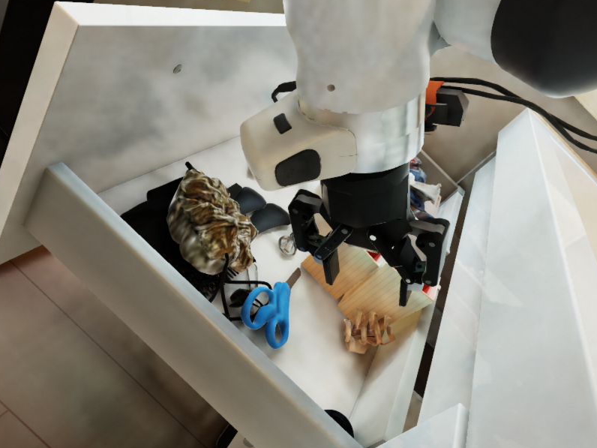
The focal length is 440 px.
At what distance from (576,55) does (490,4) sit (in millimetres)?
53

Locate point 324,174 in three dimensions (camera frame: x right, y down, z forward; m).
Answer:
(0.018, -0.033, 0.295)

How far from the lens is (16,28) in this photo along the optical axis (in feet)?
1.920

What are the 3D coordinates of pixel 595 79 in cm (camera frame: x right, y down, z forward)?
(15.1, -7.3, 21.7)

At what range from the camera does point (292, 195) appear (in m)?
0.630

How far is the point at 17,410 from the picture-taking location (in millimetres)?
836

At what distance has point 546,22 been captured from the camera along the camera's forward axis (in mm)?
201

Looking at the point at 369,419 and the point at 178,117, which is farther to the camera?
the point at 178,117

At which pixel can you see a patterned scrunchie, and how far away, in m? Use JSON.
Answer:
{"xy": [205, 241], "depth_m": 0.397}

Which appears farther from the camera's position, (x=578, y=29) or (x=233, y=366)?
(x=233, y=366)

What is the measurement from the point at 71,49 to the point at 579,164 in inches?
31.37

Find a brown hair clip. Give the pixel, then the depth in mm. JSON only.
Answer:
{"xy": [356, 343], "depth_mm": 500}

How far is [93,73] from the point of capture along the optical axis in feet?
0.953

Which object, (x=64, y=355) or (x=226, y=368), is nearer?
(x=226, y=368)

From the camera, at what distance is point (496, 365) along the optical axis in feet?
0.800

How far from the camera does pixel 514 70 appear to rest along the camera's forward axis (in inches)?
9.43

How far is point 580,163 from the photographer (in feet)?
2.542

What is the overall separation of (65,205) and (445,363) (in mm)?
319

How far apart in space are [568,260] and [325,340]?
0.275 m

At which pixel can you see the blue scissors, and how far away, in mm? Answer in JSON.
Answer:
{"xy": [278, 291], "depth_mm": 466}
